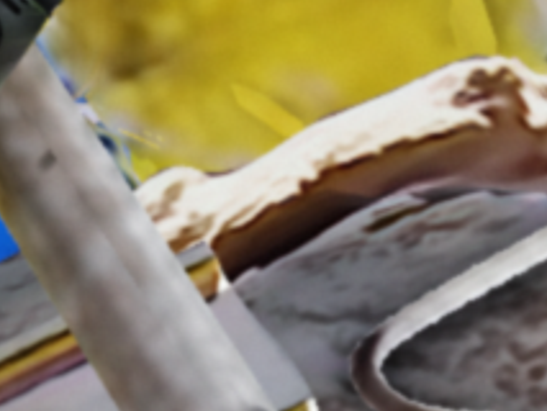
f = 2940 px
proximity winner the surface at (240,348) vs the surface at (211,373): The surface at (211,373)
proximity winner the surface at (44,350) vs the surface at (155,247): The surface at (155,247)
the surface at (145,137) depth (from camera): 146.7cm
camera-to-surface at (217,145) distance: 151.1cm
depth at the surface at (353,37): 146.5cm
Distance (the surface at (353,37), the surface at (44,350)): 71.9cm
